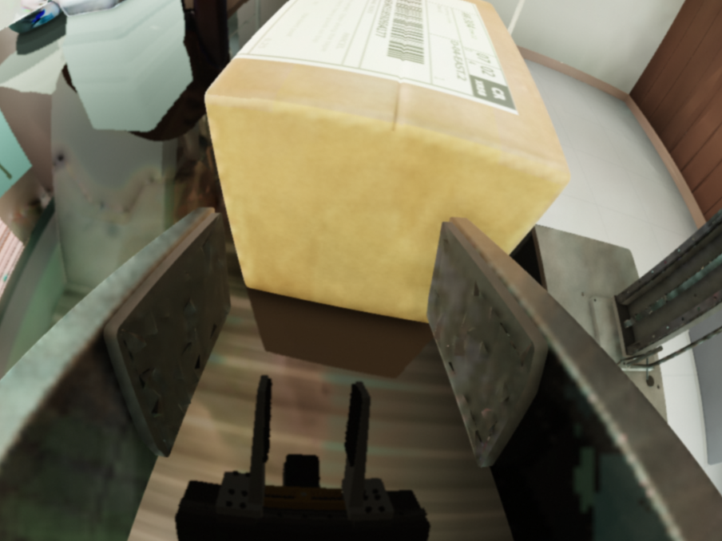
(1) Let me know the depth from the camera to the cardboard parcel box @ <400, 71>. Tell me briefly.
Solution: Depth: 82 mm.
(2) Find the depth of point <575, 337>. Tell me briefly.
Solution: I'd estimate 37 mm.
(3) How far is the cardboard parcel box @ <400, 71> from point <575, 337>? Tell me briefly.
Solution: They're about 75 mm apart.
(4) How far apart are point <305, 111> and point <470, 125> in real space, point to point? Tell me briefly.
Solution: Roughly 35 mm.
